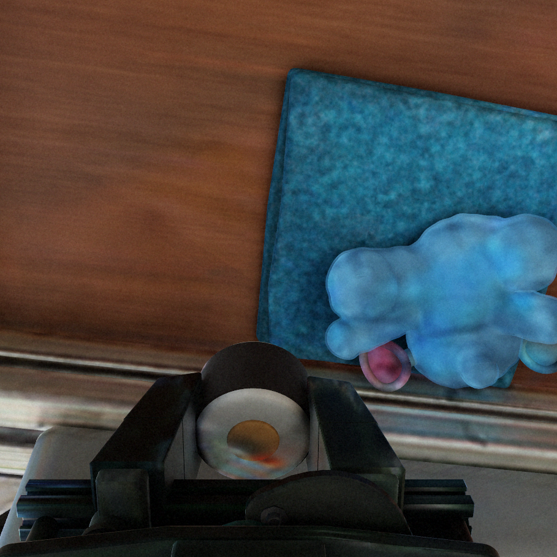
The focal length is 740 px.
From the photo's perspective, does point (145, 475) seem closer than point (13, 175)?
Yes

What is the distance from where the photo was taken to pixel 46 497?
0.159 meters

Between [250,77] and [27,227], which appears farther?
[27,227]

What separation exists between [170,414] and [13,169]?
0.381 feet

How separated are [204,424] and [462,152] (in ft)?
0.394

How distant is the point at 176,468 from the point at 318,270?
107 mm

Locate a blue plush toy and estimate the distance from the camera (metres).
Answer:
[475, 286], 0.232 metres

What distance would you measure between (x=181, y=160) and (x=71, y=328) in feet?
0.265

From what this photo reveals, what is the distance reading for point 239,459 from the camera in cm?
19.6

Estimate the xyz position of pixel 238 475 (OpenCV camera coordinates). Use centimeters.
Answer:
(-1.1, 5.3, 19.9)

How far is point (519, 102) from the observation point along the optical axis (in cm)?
23.7

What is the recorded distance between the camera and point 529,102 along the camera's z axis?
9.33 inches

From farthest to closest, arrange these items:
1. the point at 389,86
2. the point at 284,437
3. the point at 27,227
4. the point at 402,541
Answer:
the point at 27,227 > the point at 389,86 > the point at 284,437 > the point at 402,541

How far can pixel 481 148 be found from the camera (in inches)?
9.31

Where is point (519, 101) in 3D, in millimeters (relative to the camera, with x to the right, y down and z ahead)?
(77, -57, 237)

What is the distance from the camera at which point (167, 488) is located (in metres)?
0.159

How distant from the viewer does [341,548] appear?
14.1 centimetres

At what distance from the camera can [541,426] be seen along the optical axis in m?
0.271
